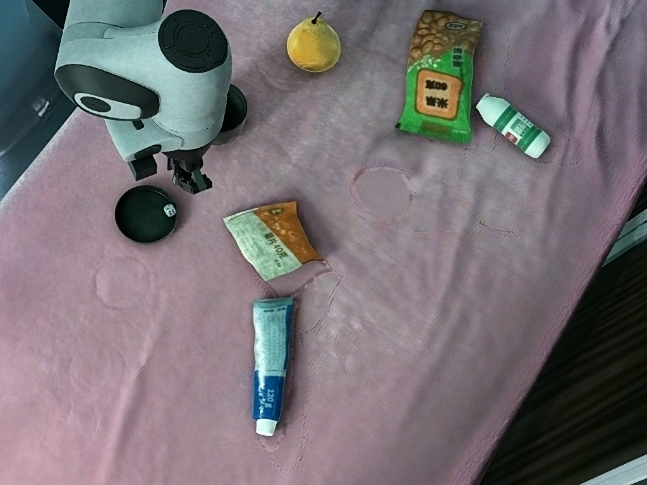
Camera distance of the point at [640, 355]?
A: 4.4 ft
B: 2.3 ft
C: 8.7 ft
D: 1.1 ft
A
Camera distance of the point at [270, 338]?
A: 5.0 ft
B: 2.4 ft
A
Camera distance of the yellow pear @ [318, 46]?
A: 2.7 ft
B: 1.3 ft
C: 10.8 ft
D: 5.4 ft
D
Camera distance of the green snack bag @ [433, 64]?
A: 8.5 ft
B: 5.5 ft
B
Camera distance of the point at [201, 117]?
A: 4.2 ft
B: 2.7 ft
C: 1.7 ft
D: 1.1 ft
A
